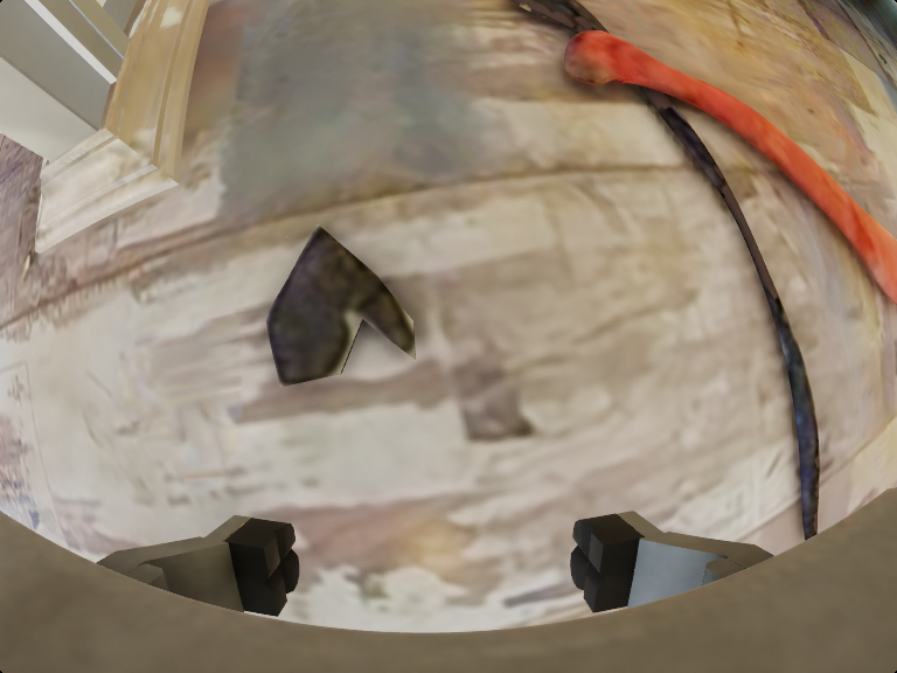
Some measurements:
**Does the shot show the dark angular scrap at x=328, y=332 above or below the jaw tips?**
The dark angular scrap at x=328, y=332 appears above the jaw tips in the shot.

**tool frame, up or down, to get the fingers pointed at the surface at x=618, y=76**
For pointing at the surface at x=618, y=76, the required vertical shift in the tool frame is up.

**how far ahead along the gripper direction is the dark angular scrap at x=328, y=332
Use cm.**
Approx. 3.7 centimeters.

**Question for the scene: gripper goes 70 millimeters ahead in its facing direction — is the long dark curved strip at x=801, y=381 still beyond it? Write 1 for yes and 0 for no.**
0

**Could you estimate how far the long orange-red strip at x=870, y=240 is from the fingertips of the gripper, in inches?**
11.2 inches in a straight line.

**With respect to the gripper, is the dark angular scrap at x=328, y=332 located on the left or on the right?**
Left, I think.

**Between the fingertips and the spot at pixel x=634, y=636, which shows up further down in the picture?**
In the picture, the spot at pixel x=634, y=636 appears further down.

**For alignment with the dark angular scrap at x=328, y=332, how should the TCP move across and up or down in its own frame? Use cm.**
Go 3.4 centimeters left and 5.4 centimeters up.

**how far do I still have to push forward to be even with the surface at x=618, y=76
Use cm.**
That'd be 2.6 centimeters.

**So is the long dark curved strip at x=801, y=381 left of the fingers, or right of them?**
right

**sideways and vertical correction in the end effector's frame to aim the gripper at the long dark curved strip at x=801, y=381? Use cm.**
The gripper should go 16.8 centimeters right and 3.3 centimeters up.

